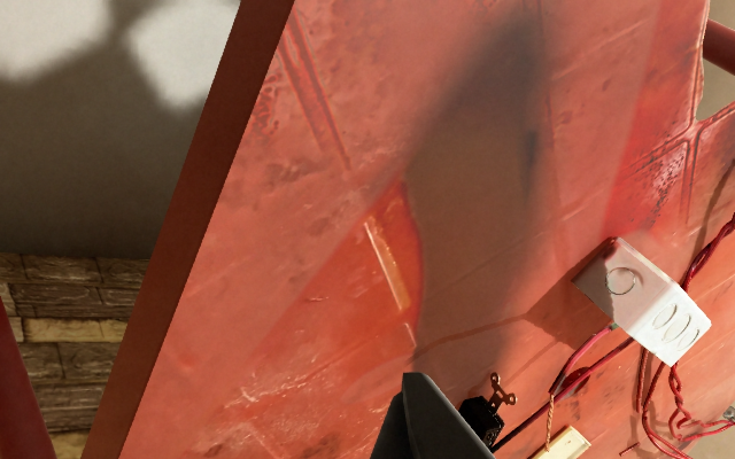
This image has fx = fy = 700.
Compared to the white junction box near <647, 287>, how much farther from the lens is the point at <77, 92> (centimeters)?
About 53.8cm.
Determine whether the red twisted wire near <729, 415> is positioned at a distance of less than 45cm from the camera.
No.
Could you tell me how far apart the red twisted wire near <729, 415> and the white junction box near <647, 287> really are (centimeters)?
About 59.7cm.
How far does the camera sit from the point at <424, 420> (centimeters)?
About 7.0cm.
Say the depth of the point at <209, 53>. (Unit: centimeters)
About 107.4cm.
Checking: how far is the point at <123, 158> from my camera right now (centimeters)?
About 110.8cm.
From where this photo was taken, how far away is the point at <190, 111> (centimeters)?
About 111.7cm.
